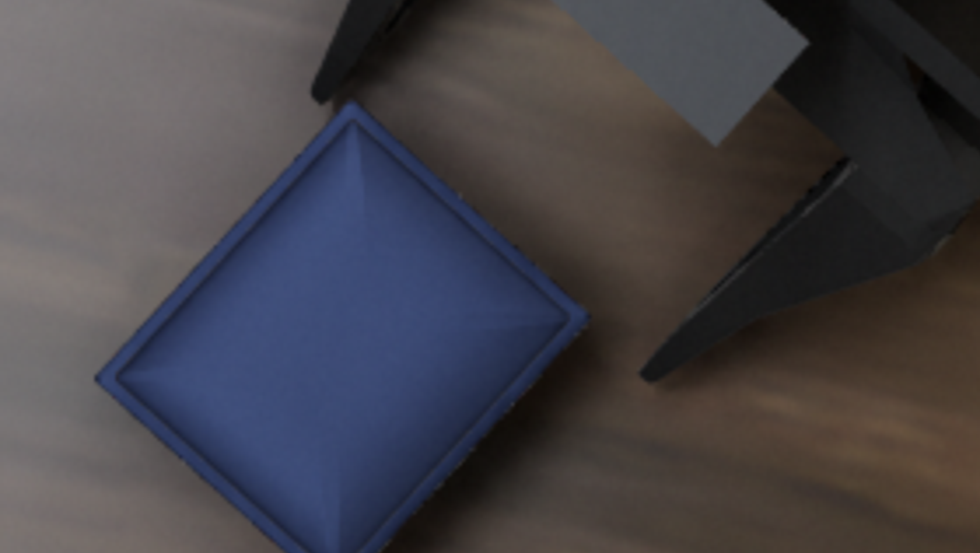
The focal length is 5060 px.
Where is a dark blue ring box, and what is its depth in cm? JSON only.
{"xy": [288, 376], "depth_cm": 87.9}
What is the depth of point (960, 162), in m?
0.870
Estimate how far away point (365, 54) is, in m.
0.913
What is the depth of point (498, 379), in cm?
88.4
